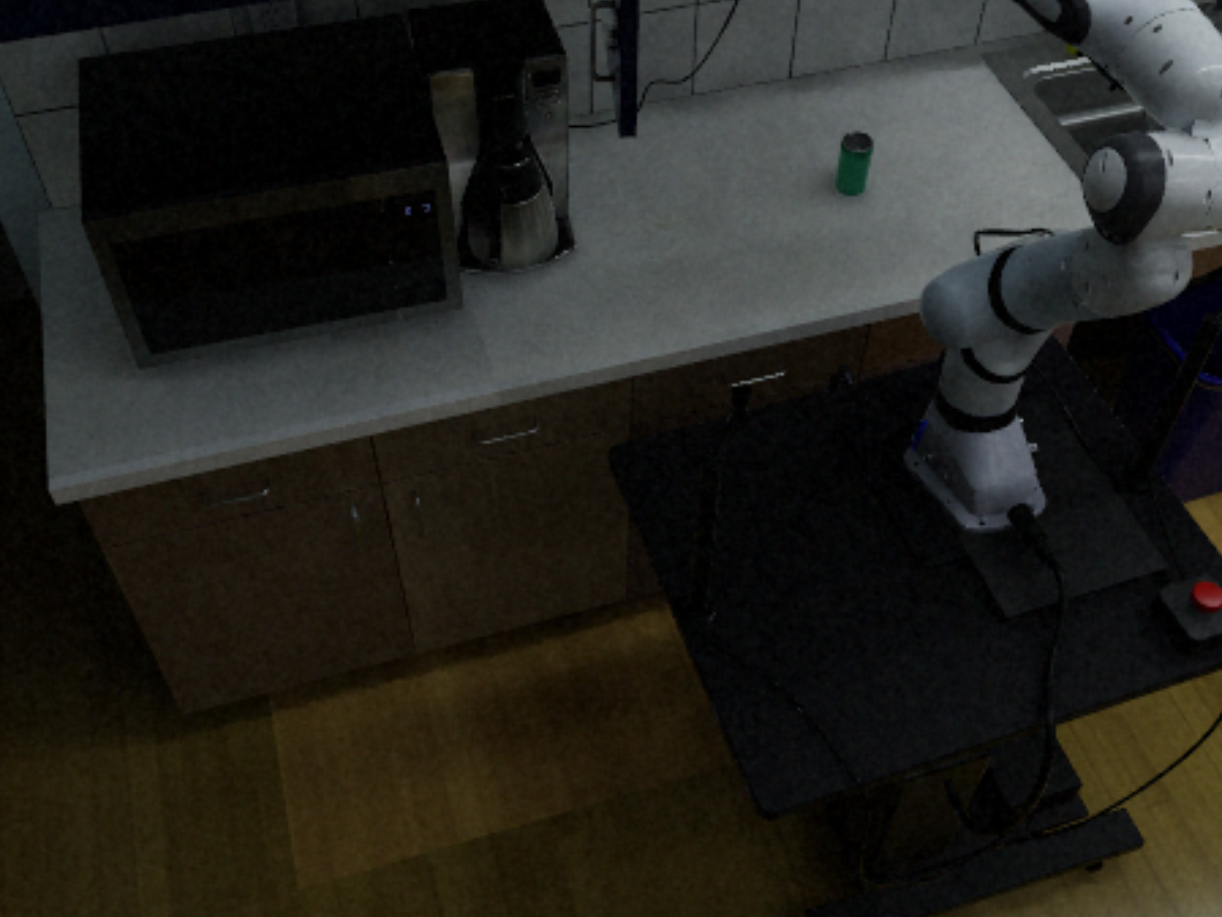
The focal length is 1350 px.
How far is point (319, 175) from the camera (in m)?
1.929
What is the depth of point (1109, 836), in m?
2.430
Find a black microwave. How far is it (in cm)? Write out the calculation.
Position in the image: (349, 210)
Edges: (82, 217), (448, 165)
Apparent size = √((448 − 82)² + (217 − 165)²) = 370 px
Real size ≈ 50.8 cm
Distance from the camera = focal length × real size ÷ apparent size = 1350 × 50.8 ÷ 370 = 185.4 cm
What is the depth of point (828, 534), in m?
1.932
